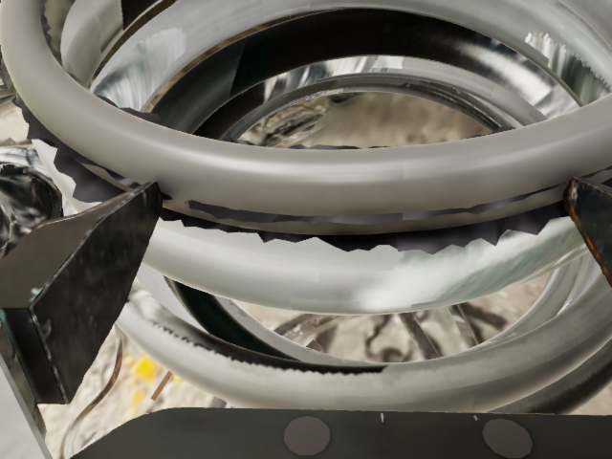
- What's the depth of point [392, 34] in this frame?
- Roughly 31.8 cm.
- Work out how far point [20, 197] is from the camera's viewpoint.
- It's 35.3 cm away.
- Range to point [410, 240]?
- 12.7 cm from the camera.
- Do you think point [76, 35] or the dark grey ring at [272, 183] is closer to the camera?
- That's the dark grey ring at [272, 183].
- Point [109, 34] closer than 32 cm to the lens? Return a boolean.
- True
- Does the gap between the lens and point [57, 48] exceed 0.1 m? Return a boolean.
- True
